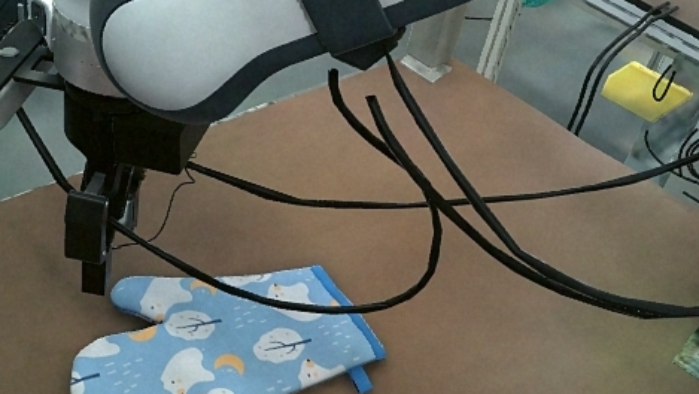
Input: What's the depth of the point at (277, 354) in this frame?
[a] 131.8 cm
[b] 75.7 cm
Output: b
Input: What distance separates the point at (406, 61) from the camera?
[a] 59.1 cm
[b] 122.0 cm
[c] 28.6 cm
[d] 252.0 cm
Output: b
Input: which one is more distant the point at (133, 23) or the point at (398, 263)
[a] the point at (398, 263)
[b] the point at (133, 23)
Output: a
